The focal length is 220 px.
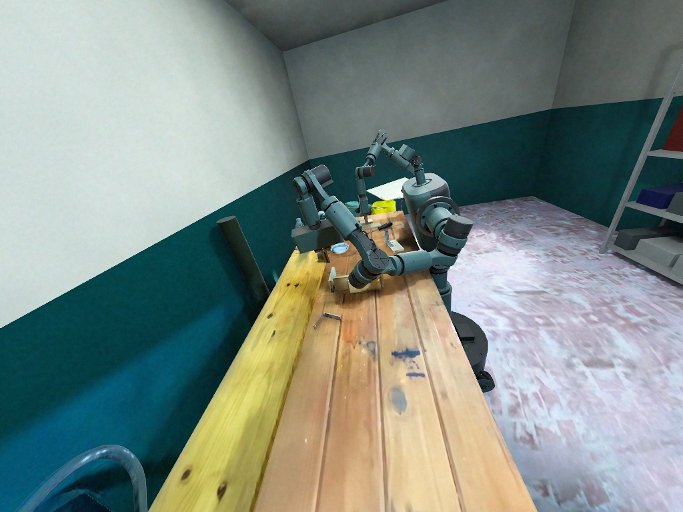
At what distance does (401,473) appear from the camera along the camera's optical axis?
387 mm

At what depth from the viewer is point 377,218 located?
1.47 meters

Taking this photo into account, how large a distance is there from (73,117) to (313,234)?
1025 mm

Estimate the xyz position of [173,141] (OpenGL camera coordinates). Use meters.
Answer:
(-0.938, 0.643, -1.231)

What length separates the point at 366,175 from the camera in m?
1.16

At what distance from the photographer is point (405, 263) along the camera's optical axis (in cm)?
63.2

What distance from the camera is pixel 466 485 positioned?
0.36 metres

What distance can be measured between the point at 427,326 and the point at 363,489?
15.45 inches

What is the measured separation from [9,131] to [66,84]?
29.1cm

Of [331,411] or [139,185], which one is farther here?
[139,185]

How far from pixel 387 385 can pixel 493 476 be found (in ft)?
0.72

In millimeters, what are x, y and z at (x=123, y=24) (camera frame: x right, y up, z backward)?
(-1028, 1094, -1040)

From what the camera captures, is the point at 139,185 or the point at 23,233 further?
the point at 139,185

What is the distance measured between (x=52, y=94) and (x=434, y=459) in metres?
1.55

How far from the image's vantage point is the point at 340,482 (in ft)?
1.29

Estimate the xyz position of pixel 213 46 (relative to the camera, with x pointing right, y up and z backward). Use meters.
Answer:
(-0.968, 1.590, -1.670)

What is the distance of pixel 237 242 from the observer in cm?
145.6

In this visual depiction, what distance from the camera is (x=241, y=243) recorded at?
147.2cm

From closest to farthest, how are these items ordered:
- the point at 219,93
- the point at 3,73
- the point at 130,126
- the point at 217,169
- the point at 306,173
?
the point at 306,173 < the point at 3,73 < the point at 130,126 < the point at 217,169 < the point at 219,93

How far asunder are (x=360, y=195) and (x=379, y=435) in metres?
1.10

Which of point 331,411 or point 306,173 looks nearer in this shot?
point 331,411

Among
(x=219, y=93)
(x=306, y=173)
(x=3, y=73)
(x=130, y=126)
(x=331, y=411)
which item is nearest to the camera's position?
(x=331, y=411)

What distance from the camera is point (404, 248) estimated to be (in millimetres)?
1059
